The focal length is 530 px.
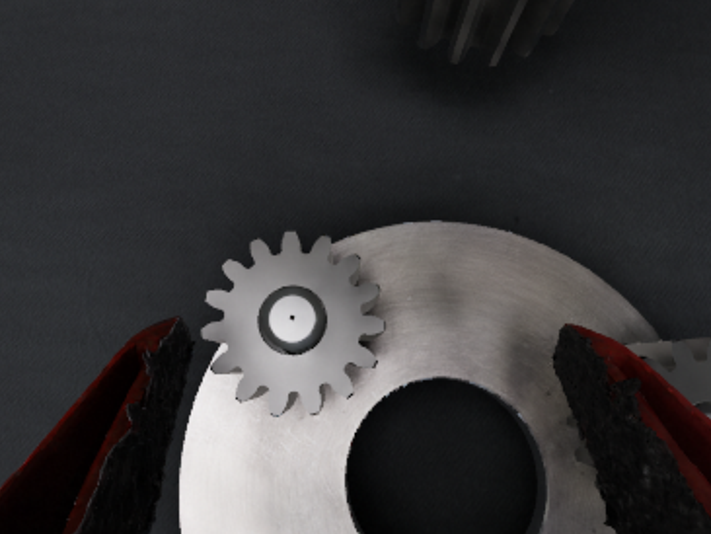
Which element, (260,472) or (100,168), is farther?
(100,168)

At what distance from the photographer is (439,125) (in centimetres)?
16.5

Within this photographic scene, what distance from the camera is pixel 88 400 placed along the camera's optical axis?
74mm

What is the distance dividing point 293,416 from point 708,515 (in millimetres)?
97

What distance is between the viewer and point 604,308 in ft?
0.48

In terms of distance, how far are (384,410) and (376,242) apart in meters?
0.05

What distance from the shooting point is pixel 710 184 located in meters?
0.16

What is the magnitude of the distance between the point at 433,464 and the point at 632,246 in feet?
0.28

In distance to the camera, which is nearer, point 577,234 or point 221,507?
point 221,507

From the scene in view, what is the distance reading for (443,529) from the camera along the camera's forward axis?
14.4 cm

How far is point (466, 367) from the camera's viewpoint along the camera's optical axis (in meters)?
0.14

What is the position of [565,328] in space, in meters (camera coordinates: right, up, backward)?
(0.038, -0.011, -0.099)

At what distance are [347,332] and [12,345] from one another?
103 millimetres

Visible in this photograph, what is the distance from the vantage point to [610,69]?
0.17m

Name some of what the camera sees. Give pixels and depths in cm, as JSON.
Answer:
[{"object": "silver planetary gear", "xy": [332, 355], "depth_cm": 11.9}]

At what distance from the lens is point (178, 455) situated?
0.14 meters

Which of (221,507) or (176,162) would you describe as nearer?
(221,507)

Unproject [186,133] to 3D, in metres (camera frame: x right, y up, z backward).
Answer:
(-0.054, 0.043, -0.163)
